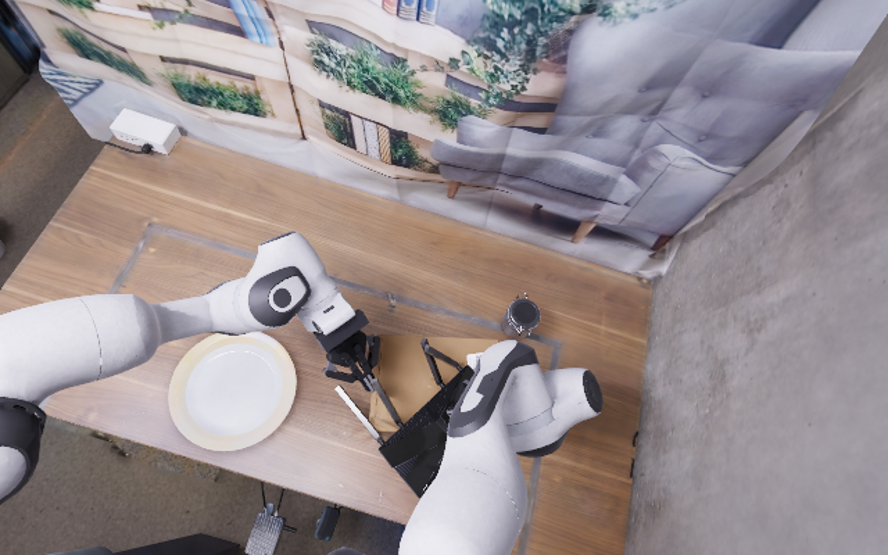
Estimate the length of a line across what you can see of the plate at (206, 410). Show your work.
Actual size: about 26.3 cm
Edges: (167, 394), (295, 389)
Size in pixels = sqrt((295 - 167)^2 + (394 - 389)^2) = 128 px
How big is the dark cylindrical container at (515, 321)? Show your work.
Actual size: about 11.0 cm
Edges: (506, 335), (534, 302)
Size in pixels = sqrt((534 - 506)^2 + (335 - 302)^2) = 43 px
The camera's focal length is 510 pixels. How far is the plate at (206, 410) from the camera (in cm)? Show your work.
Distance = focal length * actual size / size in pixels = 510 * 26.3 / 128 = 104.8 cm
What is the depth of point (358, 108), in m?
1.04
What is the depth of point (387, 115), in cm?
102.2
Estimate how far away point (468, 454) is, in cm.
58.6
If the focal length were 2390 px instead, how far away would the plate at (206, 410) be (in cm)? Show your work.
Distance = focal length * actual size / size in pixels = 2390 * 26.3 / 128 = 491.1 cm
